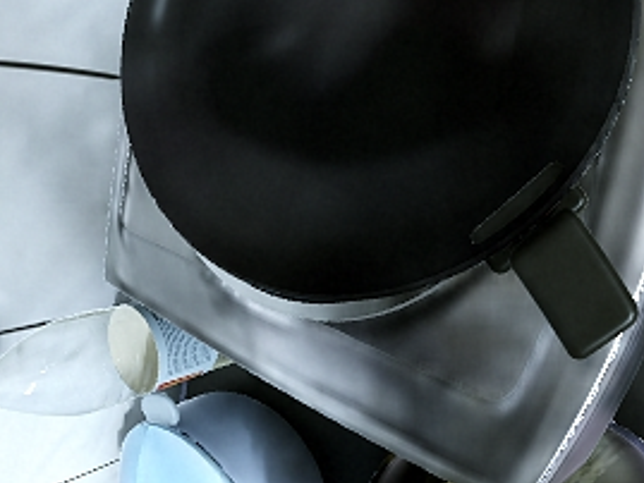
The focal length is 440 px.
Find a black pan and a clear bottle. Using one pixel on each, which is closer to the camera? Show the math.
Black pan: pixel (326, 56), depth: about 13.8 cm
Clear bottle: pixel (123, 335), depth: about 30.5 cm
Depths: 13.8 < 30.5
Closer to the camera: black pan
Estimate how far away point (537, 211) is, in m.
0.087
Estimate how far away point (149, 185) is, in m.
0.175
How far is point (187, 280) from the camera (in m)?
0.260
